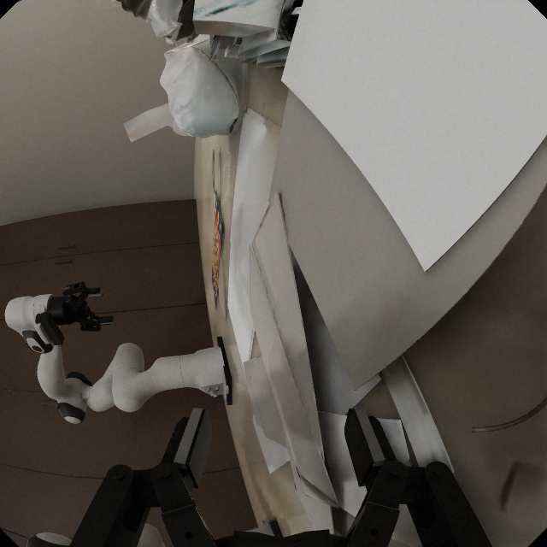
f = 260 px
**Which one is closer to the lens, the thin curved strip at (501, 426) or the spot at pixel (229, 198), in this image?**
The thin curved strip at (501, 426).

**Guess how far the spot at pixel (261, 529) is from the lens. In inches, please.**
15.8 in.

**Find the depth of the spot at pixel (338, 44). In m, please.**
0.064 m.

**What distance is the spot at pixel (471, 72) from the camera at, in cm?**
2.9 cm.

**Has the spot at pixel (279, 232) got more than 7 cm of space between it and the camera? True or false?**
True.

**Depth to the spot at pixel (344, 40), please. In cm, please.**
6.1 cm.

